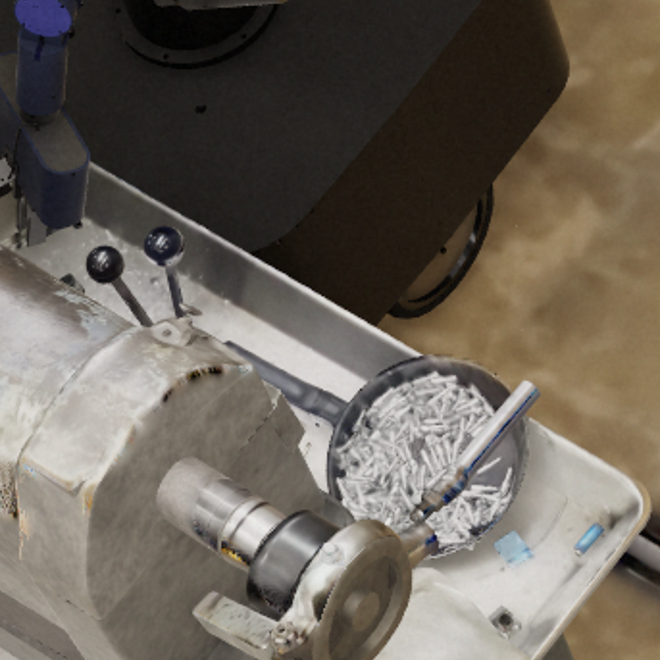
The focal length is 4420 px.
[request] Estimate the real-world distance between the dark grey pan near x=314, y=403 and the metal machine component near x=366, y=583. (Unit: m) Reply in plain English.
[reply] Measured in 3D, the distance from the dark grey pan near x=314, y=403 to the metal machine component near x=366, y=583 is 0.52 m.
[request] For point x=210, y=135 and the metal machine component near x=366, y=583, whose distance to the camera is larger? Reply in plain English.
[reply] Comparing how far point x=210, y=135 and the metal machine component near x=366, y=583 are from the camera, the farther is point x=210, y=135.
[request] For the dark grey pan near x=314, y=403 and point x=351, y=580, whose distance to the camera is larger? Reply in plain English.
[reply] Ranking the dark grey pan near x=314, y=403 and point x=351, y=580 by depth, the farther comes out as the dark grey pan near x=314, y=403.
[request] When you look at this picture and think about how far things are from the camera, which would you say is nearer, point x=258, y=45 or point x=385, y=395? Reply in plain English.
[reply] In this photo, of point x=258, y=45 and point x=385, y=395, the one closer to the camera is point x=385, y=395.
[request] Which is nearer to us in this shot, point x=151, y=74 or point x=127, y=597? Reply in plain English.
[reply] Of point x=151, y=74 and point x=127, y=597, the one in front from the camera's view is point x=127, y=597.
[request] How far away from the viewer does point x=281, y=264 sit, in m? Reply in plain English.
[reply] In camera coordinates, point x=281, y=264 has a depth of 4.81 m.
